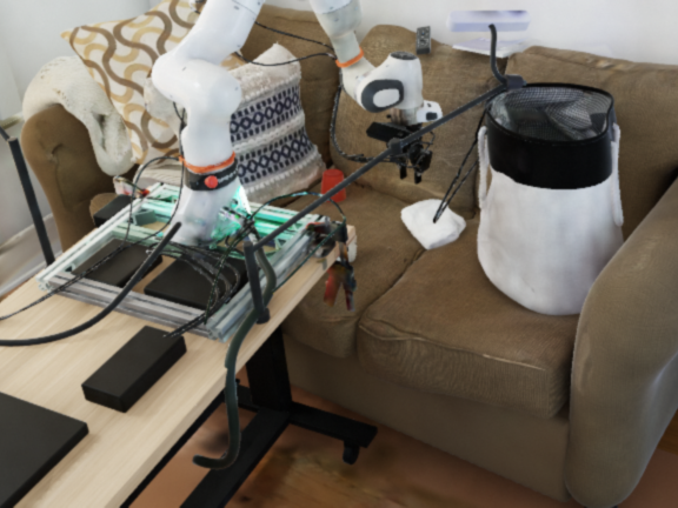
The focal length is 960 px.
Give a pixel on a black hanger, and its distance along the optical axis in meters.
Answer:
(437, 214), 2.275 meters

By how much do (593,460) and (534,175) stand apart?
67.2 centimetres

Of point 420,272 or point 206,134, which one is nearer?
point 206,134

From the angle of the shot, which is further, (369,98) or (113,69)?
(113,69)

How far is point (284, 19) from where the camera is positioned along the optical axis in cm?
308.7

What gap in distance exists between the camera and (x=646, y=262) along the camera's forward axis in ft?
6.613

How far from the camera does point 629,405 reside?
6.909 ft

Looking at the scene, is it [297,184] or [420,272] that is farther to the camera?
[297,184]

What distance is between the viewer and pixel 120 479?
1.664 metres

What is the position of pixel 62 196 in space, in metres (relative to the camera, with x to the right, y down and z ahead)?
(-0.863, -0.179, 3.024)

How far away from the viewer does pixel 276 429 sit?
2634mm

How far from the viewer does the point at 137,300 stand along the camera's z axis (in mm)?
2044

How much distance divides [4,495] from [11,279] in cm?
199.9

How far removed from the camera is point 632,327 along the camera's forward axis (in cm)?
197.1

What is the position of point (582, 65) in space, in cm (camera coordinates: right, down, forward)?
(65.8, -51.2, 259.8)

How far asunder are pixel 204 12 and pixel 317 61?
939mm

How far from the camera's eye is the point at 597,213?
2.200m

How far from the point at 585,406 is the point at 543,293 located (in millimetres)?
306
